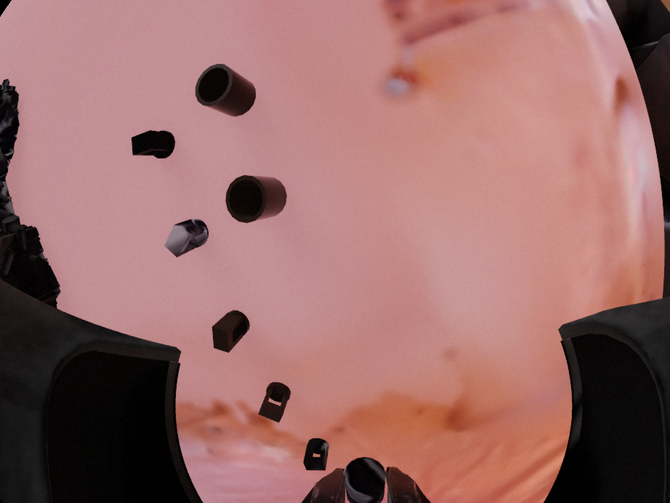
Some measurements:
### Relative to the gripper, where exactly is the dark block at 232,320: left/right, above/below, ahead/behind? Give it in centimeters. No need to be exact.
5 left, then 5 up, then 2 forward

